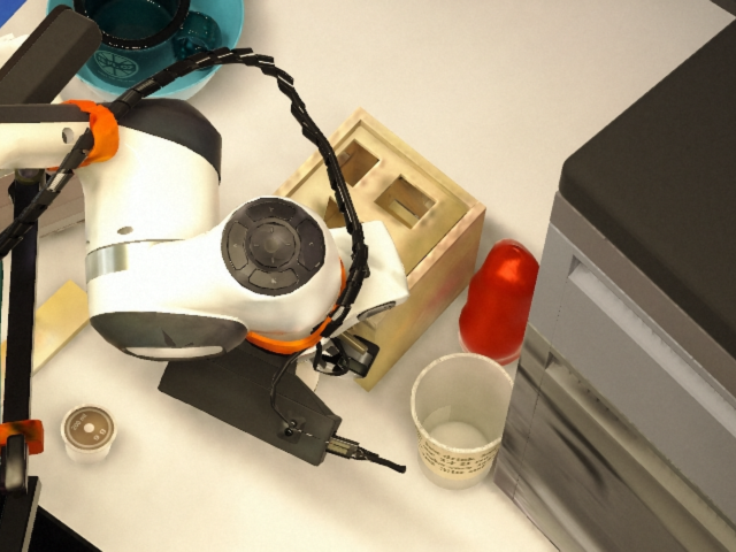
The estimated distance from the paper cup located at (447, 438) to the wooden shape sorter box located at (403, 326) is 0.4 ft.
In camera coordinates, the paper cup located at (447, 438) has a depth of 7.0 ft.
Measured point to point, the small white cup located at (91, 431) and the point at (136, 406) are 0.2 ft apart.
